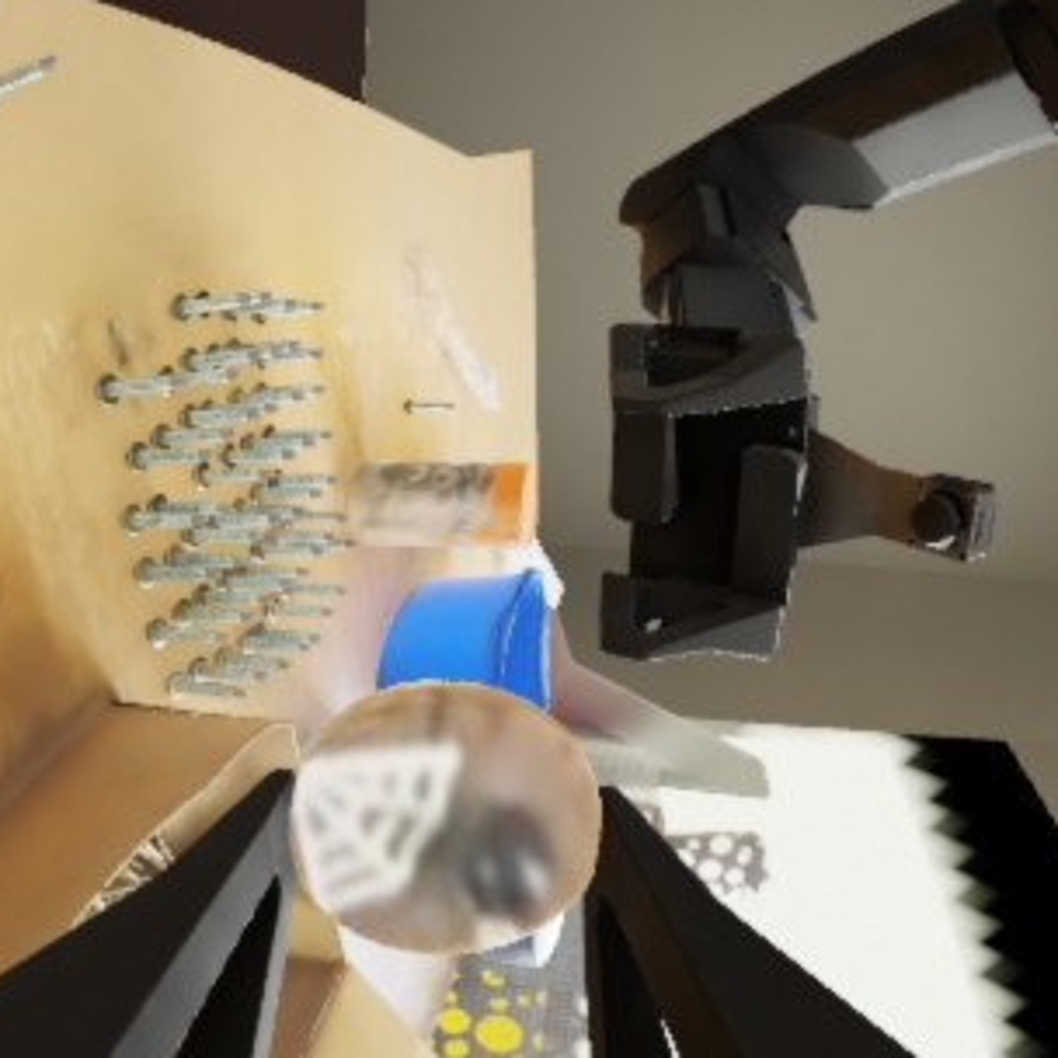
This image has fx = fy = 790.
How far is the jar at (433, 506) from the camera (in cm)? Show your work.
Physical size ≈ 9.7 cm
Edge pixels: (345, 506), (486, 506)
Size in pixels = 486 − 345 = 141 px
Depth = focal length × physical size ÷ size in pixels = 790 × 9.7 ÷ 141 = 54.3 cm
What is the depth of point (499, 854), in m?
0.103
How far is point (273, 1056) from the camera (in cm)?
31.0
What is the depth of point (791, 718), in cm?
171.5
